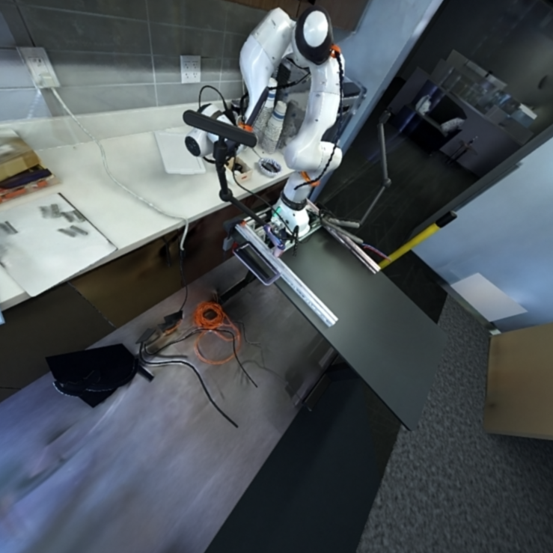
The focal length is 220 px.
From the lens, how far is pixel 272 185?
1.390 m

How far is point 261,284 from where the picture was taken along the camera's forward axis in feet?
6.355

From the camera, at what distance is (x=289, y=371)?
1.662 metres

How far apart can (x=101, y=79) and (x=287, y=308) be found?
5.651 ft

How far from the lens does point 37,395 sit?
1154 millimetres

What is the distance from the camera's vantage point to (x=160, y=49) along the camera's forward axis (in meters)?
0.944

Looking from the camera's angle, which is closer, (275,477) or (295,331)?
(275,477)

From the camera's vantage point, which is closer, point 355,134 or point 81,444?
point 81,444

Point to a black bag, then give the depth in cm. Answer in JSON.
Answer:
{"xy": [109, 374], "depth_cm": 116.5}

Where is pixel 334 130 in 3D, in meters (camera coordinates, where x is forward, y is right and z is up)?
(1.474, 0.402, 1.004)

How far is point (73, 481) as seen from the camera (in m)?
1.062

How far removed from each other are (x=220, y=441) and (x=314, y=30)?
6.202 feet

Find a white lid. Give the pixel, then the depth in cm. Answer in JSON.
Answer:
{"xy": [168, 144], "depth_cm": 114.6}

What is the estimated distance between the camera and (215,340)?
1585 mm

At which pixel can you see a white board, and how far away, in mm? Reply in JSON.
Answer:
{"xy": [37, 247], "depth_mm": 711}

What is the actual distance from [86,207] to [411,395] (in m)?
1.534

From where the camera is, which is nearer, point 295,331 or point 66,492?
point 66,492

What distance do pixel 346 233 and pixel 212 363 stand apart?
121.9 centimetres

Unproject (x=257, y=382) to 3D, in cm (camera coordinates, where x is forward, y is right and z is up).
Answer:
(155.1, -13.3, -75.3)

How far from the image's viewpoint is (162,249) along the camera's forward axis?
3.452ft
